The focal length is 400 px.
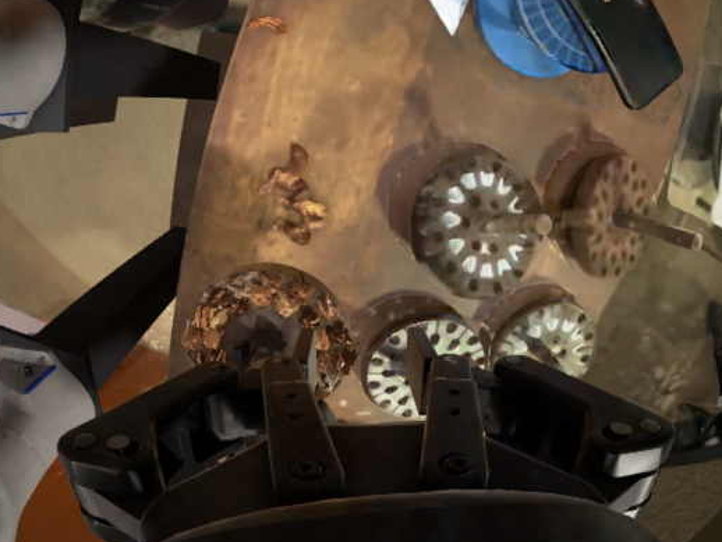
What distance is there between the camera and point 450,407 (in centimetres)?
7.9

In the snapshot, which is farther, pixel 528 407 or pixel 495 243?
pixel 495 243

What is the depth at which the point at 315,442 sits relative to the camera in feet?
0.220

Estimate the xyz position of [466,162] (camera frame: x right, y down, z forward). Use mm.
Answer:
(102, -105, 367)

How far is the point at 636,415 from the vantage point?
0.237 feet

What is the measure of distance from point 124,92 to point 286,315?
1.896 feet

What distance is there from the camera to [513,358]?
0.110m

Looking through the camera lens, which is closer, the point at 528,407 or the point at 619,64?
the point at 528,407

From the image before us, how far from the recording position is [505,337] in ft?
1.449

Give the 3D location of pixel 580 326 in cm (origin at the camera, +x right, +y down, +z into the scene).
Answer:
(27.0, 6.9, 43.5)

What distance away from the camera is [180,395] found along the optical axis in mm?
90

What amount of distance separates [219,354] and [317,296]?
86 mm

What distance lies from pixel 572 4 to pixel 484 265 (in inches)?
10.23

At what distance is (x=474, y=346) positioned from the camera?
1.446 ft

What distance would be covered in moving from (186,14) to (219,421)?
1.213 meters

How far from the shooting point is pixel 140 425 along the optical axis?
0.074 metres

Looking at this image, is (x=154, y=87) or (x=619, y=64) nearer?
(x=619, y=64)
